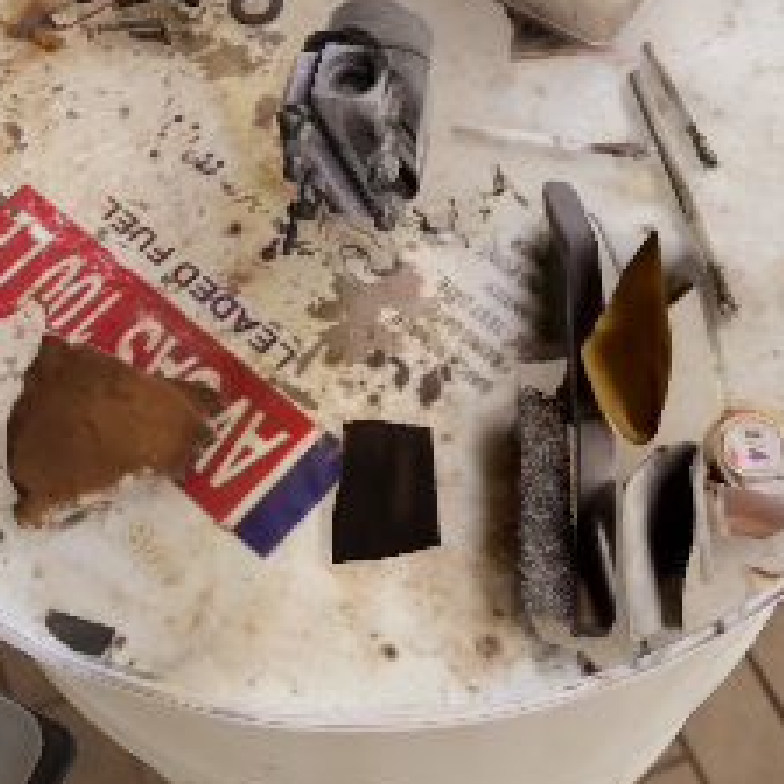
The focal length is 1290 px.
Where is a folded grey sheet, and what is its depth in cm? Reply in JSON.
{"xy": [666, 530], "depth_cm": 54.9}
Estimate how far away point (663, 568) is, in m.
0.542
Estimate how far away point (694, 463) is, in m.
0.546
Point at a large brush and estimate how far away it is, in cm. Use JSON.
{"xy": [558, 537], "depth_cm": 54.4}
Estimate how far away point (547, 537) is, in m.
0.541
